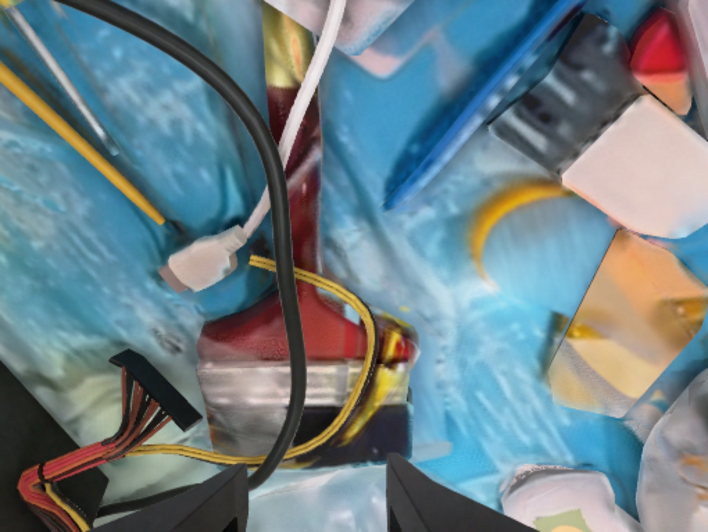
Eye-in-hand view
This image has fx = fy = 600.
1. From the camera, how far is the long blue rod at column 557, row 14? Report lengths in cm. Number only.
19.9
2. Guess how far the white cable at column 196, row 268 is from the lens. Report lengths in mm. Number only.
253
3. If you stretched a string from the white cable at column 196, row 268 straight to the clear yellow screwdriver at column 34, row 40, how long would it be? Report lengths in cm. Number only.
10.1
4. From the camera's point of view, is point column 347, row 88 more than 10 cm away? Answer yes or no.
Yes
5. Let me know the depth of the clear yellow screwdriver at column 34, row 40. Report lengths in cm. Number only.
20.0
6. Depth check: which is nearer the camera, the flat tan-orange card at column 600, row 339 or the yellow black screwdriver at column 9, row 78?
yellow black screwdriver
